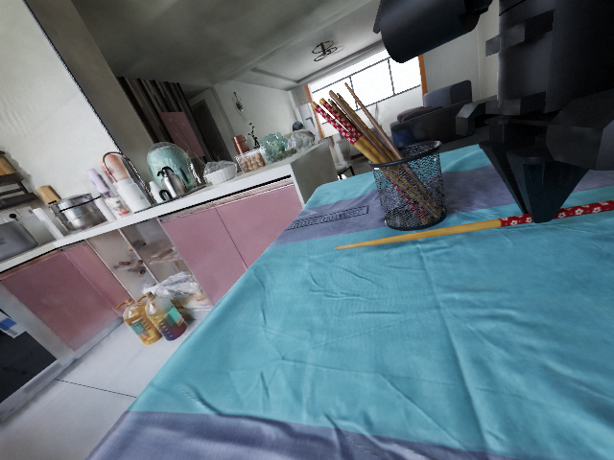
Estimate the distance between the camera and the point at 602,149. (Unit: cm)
about 9.8 centimeters
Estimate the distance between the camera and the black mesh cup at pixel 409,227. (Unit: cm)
about 30.4 centimeters
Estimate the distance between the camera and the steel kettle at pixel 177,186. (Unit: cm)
about 126.0 centimeters
